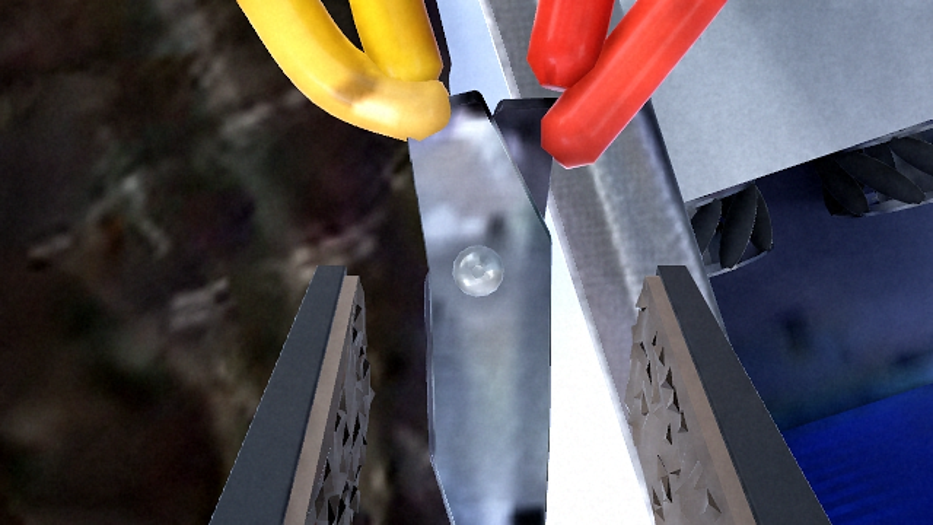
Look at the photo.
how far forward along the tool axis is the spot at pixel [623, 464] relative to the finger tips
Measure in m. 0.065
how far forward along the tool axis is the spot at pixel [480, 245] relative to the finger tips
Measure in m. 0.009
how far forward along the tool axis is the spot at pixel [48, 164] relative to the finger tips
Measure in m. 0.096
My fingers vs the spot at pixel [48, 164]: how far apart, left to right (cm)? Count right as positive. -11.7
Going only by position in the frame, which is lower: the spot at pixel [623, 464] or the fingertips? the spot at pixel [623, 464]
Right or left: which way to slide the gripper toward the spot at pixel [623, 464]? right
